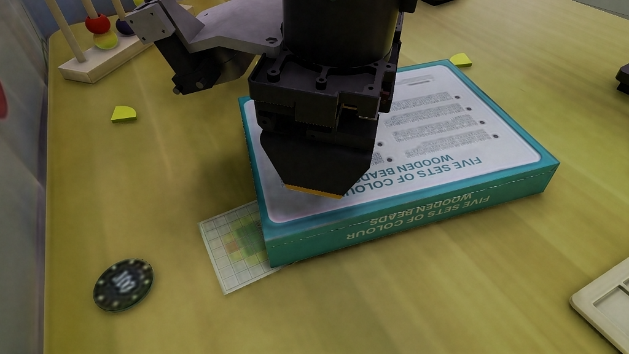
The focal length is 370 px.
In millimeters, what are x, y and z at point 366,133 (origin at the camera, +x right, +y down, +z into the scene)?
(26, -22, 185)

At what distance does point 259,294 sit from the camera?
0.249 metres

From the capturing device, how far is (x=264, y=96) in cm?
16.8

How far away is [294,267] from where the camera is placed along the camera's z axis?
0.261 metres

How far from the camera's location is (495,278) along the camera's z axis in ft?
0.813

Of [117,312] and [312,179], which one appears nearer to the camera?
[312,179]

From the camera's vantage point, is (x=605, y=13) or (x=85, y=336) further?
(x=605, y=13)

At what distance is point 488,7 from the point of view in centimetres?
55.6

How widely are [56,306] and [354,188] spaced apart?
0.218 metres

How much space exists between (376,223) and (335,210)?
3.2cm

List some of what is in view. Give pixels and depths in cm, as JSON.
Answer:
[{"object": "yellow wooden bead", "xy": [104, 39], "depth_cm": 46.9}, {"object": "wooden peg stacking toy", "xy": [85, 64], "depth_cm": 45.5}, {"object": "teal game box", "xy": [412, 221], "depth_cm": 26.9}, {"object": "black poker chip", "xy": [113, 292], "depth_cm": 25.1}, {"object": "yellow quarter circle tile", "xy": [461, 59], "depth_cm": 44.1}]

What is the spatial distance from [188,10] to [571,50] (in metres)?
0.531

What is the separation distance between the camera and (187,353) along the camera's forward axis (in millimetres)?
224

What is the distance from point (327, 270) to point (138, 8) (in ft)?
0.633

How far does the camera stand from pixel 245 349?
0.224m

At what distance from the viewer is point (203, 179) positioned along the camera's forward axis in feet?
1.076

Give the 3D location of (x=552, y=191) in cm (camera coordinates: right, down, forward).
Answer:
(19.2, 1.2, 29.8)

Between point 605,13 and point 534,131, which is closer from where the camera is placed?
point 534,131
